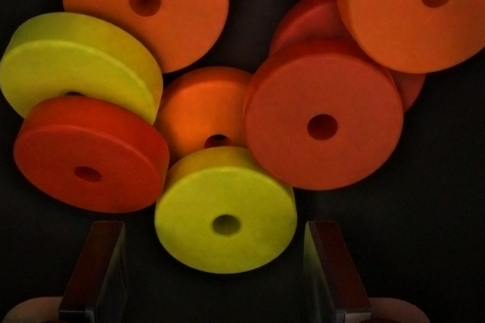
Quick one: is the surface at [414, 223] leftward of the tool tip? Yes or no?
No
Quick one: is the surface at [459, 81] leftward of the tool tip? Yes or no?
No
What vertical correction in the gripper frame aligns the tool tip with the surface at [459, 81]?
3.9 cm up
